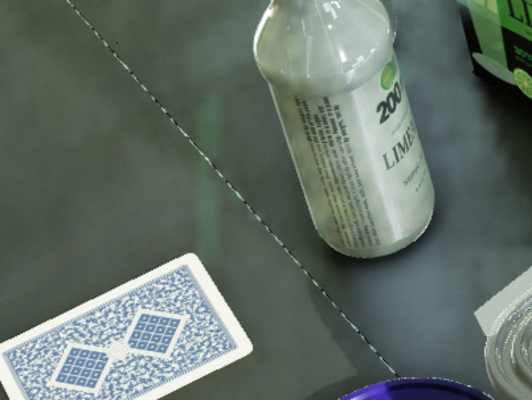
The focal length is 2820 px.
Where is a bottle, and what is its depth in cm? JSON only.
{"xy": [322, 66], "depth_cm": 100.0}
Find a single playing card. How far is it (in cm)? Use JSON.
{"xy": [175, 323], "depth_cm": 106.1}
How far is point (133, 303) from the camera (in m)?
1.075
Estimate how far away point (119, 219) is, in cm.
111.7
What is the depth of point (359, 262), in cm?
106.4
